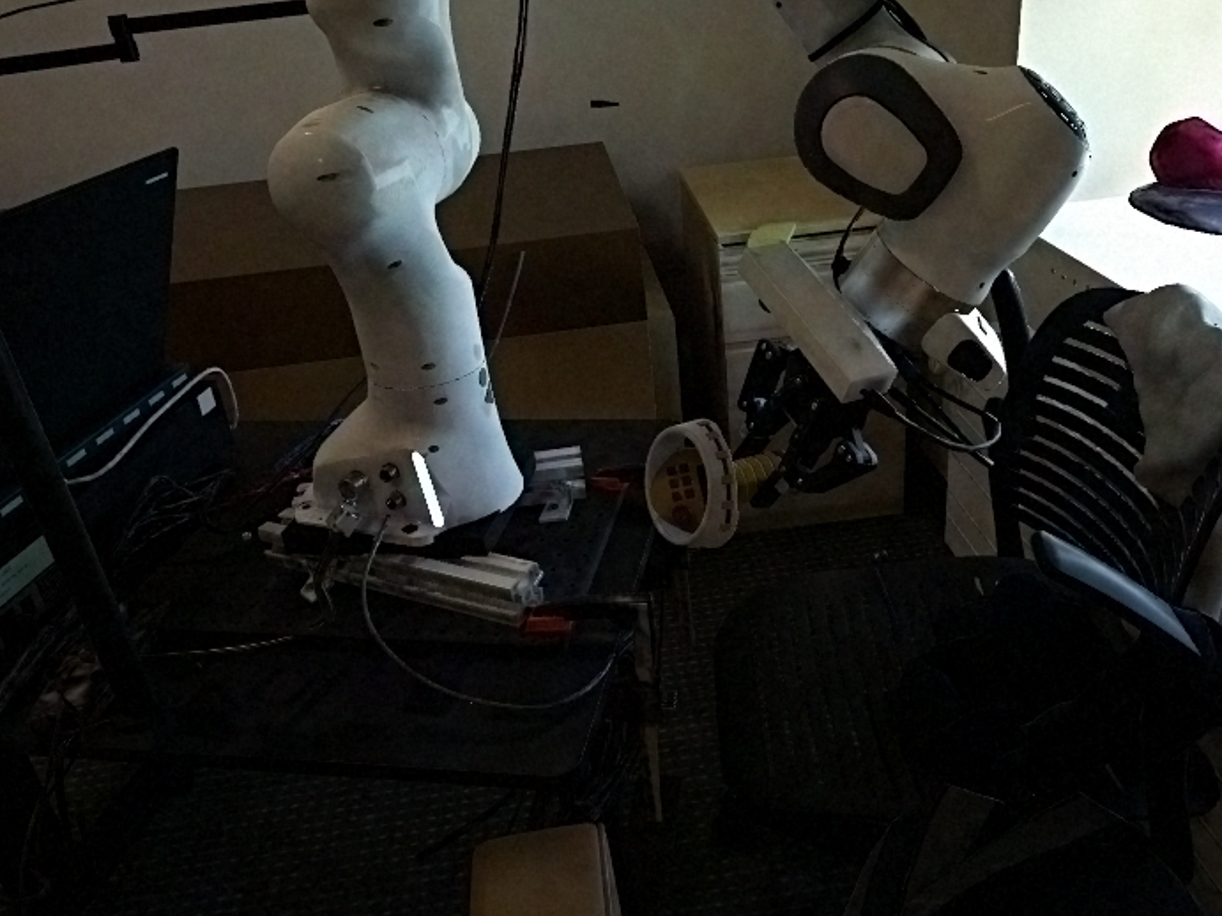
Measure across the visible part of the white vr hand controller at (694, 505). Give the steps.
Actual size ~ 8.6 cm
Edge pixels: (678, 544), (723, 437)
Size in the image = sqrt((723 - 678)**2 + (544 - 437)**2) = 116 px
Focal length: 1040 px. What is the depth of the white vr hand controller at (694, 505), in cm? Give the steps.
Depth = focal length * actual size / size in the image = 1040 * 8.6 / 116 = 77.1 cm
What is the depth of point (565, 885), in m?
0.746
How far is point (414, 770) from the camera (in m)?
0.802
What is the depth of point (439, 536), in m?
0.953
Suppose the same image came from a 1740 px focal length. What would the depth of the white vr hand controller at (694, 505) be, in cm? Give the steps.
Depth = focal length * actual size / size in the image = 1740 * 8.6 / 116 = 129.0 cm
